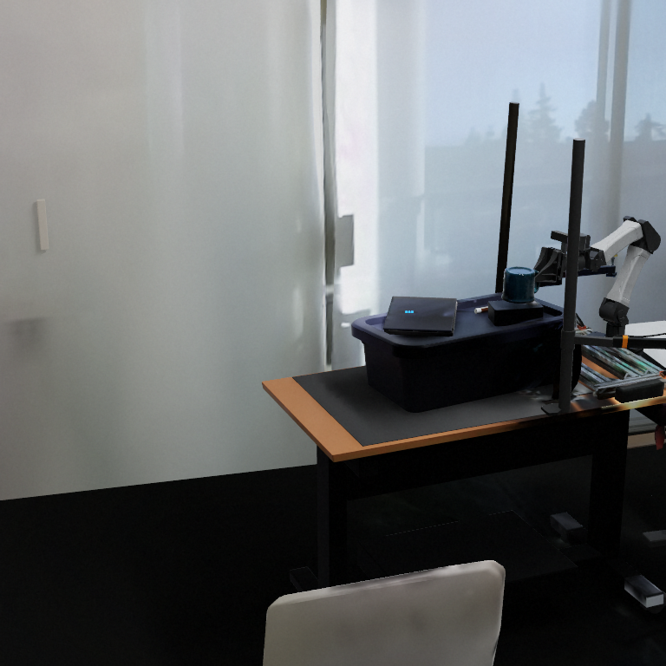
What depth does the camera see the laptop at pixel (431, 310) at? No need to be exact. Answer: 4.4 m.
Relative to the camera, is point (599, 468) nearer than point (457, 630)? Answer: No.
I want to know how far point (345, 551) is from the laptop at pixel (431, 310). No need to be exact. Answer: 0.8 m.
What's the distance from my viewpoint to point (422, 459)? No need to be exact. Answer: 4.4 m.
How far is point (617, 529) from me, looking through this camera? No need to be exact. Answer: 4.8 m.
